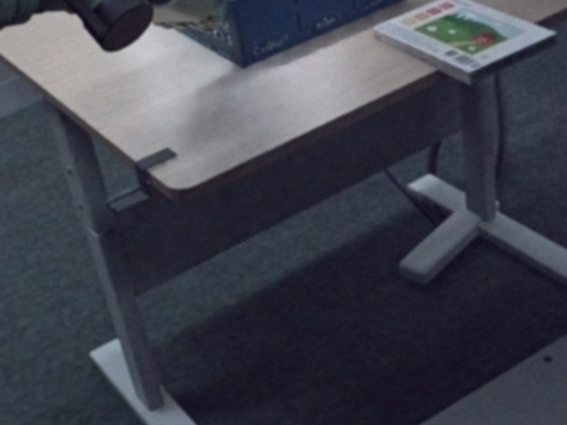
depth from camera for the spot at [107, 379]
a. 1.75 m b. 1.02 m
a. 1.75 m
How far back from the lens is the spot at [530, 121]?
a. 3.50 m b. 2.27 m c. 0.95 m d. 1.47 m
b. 2.27 m
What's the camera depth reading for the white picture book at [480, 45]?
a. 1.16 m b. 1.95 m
a. 1.16 m
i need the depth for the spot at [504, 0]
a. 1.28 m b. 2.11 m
a. 1.28 m
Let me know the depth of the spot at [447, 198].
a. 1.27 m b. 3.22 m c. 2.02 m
c. 2.02 m
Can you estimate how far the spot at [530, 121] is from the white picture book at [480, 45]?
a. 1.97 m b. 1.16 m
b. 1.16 m
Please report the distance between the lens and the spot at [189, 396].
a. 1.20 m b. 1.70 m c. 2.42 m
b. 1.70 m
